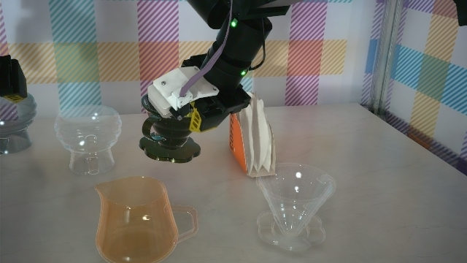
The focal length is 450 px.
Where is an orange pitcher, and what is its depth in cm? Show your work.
Location: (139, 229)
Opposite edges: (99, 220), (197, 218)
Span in the image = sqrt((197 - 99)**2 + (220 - 218)**2) = 98 px
Real span ~ 11.9 cm
Distance from the camera = focal length * real span / span in the image = 450 * 11.9 / 98 = 54.6 cm
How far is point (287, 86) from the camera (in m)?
1.114
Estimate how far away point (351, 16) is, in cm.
108.6
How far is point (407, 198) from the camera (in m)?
0.741
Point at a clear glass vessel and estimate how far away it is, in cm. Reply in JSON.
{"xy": [85, 134], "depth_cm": 72.2}
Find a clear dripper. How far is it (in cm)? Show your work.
Location: (305, 183)
Opposite edges: (282, 247), (300, 163)
Span in the image = sqrt((300 - 282)**2 + (247 - 163)**2) = 86 px
Real span ~ 12.4 cm
Distance from the camera = focal length * real span / span in the image = 450 * 12.4 / 86 = 64.9 cm
